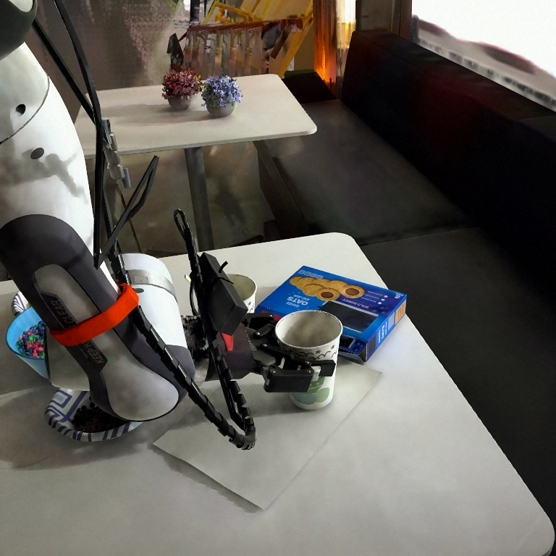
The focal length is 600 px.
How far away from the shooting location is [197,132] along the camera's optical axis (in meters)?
1.865

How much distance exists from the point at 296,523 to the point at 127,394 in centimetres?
26.9

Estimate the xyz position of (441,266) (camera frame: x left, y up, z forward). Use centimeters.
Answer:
(-43.8, 3.2, 160.4)

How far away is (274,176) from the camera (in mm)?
2379

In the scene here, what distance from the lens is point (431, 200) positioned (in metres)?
1.935

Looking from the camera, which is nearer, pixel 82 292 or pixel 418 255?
pixel 82 292

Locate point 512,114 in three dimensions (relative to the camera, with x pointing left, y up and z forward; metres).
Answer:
(-0.656, 0.456, 1.678)

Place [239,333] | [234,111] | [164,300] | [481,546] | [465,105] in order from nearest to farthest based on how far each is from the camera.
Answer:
[164,300]
[481,546]
[239,333]
[465,105]
[234,111]

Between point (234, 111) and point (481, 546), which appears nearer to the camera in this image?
point (481, 546)

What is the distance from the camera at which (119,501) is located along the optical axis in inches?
28.16

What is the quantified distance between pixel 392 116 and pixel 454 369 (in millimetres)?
1388

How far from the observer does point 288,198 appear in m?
2.141

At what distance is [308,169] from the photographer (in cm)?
223.1

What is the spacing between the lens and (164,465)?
757mm

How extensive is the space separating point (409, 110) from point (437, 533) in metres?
1.841

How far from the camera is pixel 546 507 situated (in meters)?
0.970

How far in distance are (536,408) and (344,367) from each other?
48.4cm
